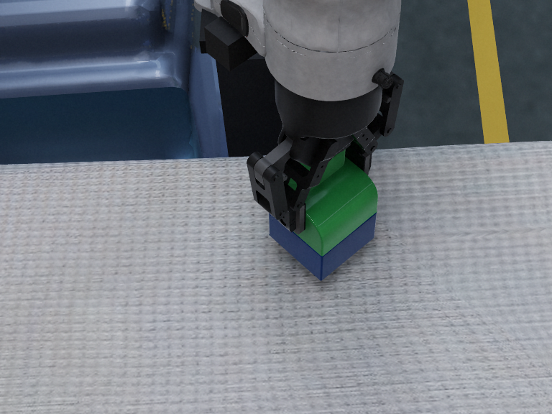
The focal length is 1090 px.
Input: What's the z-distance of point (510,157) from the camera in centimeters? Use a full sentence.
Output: The estimated depth of point (510,157) from the camera is 98.4 centimeters.
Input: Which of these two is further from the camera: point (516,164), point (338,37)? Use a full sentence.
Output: Comparing point (338,37) and point (516,164), the more distant object is point (516,164).
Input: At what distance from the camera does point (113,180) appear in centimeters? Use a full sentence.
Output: Point (113,180) sits 99.2 centimeters from the camera.
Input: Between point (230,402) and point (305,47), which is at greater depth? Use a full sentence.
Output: Depth comparison of point (230,402) and point (305,47): the farther is point (230,402).
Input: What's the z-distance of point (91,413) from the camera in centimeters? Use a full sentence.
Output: Point (91,413) sits 85.5 centimeters from the camera.
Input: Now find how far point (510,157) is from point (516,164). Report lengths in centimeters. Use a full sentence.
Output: The actual distance between point (516,164) and point (510,157) is close to 0.9 centimeters.
